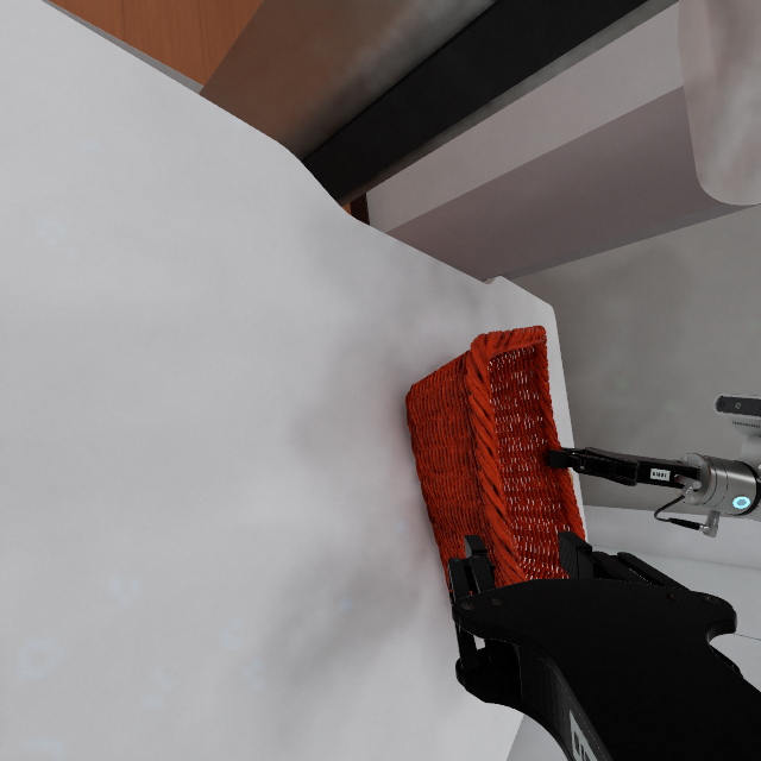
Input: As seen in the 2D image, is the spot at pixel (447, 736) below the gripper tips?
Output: Yes.
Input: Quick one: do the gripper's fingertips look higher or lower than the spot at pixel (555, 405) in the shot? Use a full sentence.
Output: The gripper's fingertips are lower in the shot.
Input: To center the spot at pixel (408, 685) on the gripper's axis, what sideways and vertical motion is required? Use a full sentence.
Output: Move the gripper 5.8 centimeters to the left and 13.8 centimeters down.
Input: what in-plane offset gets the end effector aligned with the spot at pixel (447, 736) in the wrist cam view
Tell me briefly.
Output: Roughly 2.4 centimeters to the left and 20.6 centimeters down.
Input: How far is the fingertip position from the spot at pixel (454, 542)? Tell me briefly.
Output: About 11.7 centimeters.
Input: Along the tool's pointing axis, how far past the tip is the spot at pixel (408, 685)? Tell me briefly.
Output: Approx. 8.6 centimeters.
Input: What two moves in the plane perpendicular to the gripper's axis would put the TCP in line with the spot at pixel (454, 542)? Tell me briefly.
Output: You'd move 1.8 centimeters to the left and 3.9 centimeters down.
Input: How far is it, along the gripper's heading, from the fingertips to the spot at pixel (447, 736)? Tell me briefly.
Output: Close to 12.3 centimeters.
